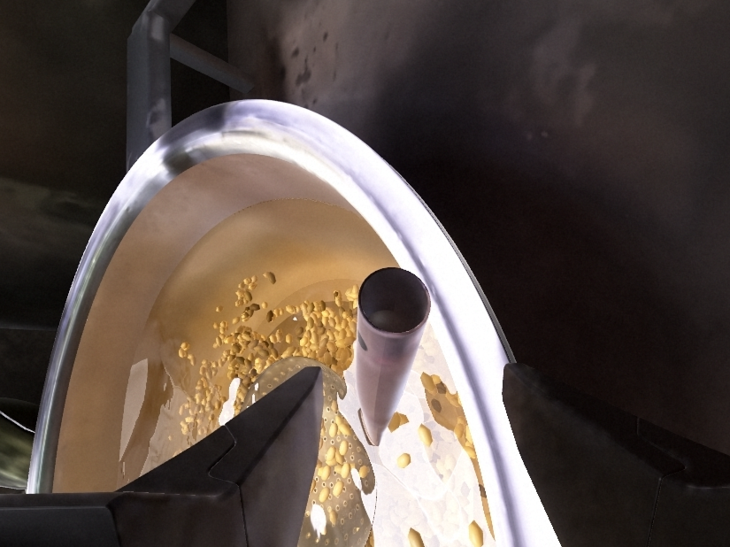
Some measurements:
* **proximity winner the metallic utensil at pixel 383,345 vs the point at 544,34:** the metallic utensil at pixel 383,345
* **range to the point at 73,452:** 55.1 centimetres
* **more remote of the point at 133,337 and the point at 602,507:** the point at 133,337
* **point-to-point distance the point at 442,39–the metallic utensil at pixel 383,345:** 43.5 centimetres
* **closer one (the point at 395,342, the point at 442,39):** the point at 395,342
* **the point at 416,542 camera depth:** 23.8 centimetres
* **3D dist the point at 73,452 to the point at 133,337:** 15.9 centimetres
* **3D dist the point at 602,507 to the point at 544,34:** 42.1 centimetres
